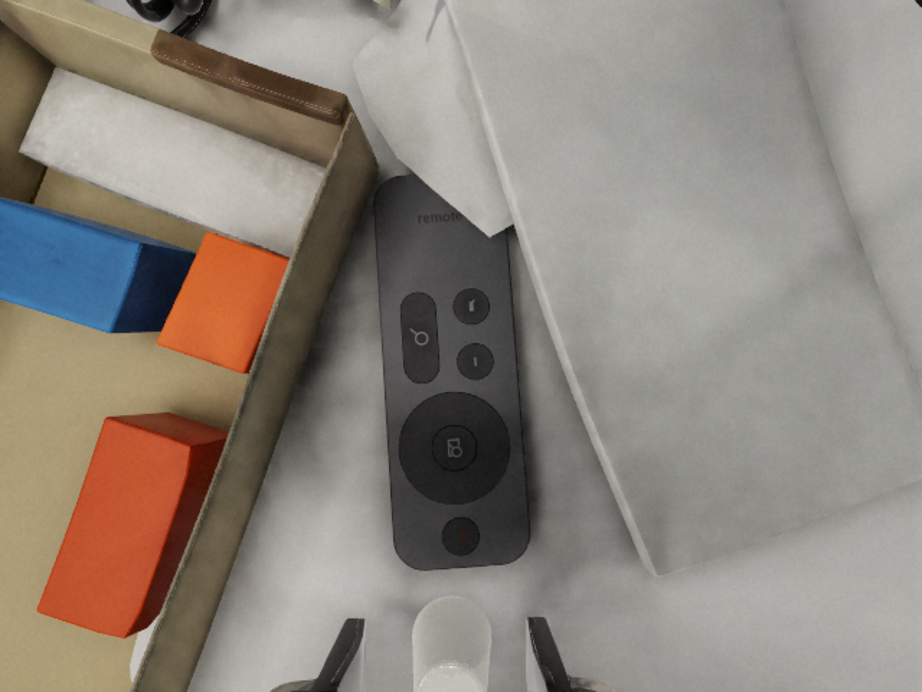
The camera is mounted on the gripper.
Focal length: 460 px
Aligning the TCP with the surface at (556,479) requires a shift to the right.
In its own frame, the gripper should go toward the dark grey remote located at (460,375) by 4 mm right and 86 mm up.
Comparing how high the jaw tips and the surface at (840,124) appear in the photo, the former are lower.
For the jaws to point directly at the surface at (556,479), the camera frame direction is up.
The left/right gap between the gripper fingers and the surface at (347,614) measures 36 mm left.
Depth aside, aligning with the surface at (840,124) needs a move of 152 mm right and 183 mm up.
